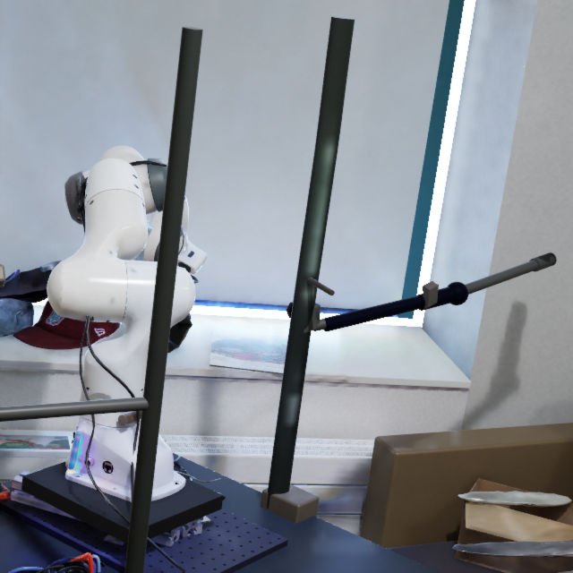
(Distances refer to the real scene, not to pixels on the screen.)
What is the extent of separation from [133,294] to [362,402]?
1.089 meters

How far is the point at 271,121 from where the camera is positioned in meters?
3.447

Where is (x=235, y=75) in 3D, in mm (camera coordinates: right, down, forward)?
(-127, -520, 3393)

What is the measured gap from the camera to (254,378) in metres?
3.212

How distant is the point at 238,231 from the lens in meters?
3.516

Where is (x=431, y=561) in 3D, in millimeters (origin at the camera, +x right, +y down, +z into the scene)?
(327, 619, 3094)

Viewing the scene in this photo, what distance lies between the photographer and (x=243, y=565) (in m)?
2.354

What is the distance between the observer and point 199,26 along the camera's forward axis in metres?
3.338

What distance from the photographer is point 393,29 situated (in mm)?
3443

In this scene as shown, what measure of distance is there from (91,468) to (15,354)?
29.93 inches

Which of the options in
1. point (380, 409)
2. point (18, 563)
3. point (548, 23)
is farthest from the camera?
point (380, 409)

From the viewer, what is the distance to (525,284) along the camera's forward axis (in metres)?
3.306

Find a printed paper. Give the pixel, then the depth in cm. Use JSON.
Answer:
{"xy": [269, 353], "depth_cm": 333.2}

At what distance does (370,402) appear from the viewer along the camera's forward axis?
3.311 meters

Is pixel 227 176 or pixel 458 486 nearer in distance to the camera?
pixel 458 486

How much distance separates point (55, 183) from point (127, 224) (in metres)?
1.009

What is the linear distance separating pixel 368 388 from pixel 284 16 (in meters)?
0.931

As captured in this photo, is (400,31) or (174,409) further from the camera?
(400,31)
